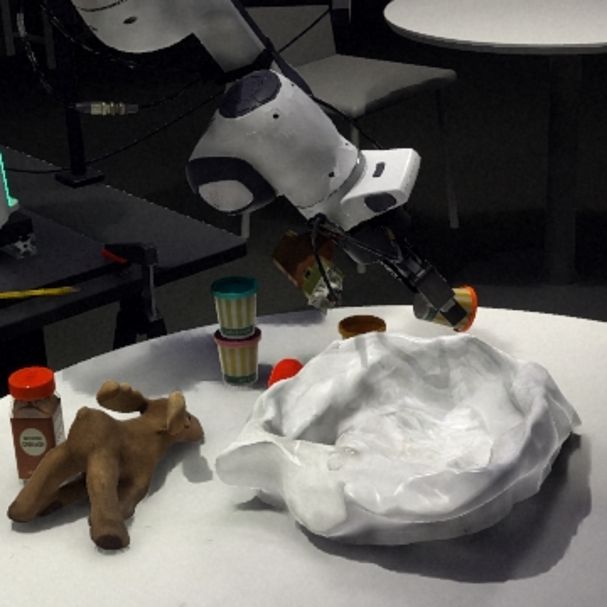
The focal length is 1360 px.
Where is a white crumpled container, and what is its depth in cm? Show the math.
Pixel: (326, 439)
Edges: (294, 376), (522, 500)
Span in the image = sqrt((522 - 294)^2 + (500 - 376)^2) = 260 px
Actual span: about 25.0 cm
Distance = focal length * actual span / span in the image = 1360 * 25.0 / 260 = 130.8 cm
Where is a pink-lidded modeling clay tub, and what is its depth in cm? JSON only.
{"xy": [231, 361], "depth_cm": 145.4}
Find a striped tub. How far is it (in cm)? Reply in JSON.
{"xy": [424, 309], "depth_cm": 148.9}
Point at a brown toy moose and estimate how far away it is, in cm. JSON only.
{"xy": [123, 464], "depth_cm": 125.1}
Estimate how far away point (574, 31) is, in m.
2.867
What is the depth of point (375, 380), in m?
1.335
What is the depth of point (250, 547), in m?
1.182
